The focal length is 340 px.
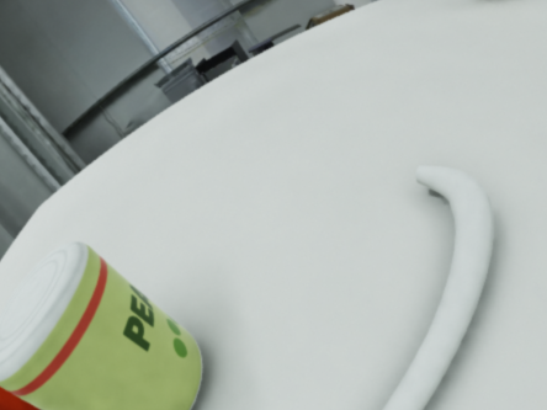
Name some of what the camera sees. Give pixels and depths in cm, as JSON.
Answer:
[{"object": "white curved rod", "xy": [473, 219], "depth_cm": 7.5}, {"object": "green can", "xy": [67, 358], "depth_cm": 5.5}]

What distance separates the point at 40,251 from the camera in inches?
11.97

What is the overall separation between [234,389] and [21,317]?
0.059 metres

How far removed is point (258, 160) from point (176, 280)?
0.080 m

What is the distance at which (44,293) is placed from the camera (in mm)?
62

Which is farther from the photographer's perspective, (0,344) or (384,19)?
(384,19)

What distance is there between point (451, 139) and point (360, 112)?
0.197 feet

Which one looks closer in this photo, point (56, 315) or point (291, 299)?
point (56, 315)

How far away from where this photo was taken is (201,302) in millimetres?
116

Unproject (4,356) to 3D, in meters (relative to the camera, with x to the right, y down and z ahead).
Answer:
(-0.057, 0.030, 0.050)

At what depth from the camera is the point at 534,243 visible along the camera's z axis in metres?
0.072

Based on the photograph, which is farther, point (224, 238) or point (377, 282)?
point (224, 238)

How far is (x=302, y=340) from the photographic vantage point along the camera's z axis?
85 millimetres

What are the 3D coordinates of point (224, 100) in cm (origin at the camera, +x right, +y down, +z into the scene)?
(-4.7, -10.8, 33.5)

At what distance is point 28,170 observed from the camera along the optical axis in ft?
4.189

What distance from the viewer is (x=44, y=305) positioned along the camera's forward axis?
0.057 meters

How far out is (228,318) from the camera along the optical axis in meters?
0.104

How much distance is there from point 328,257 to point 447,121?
81mm
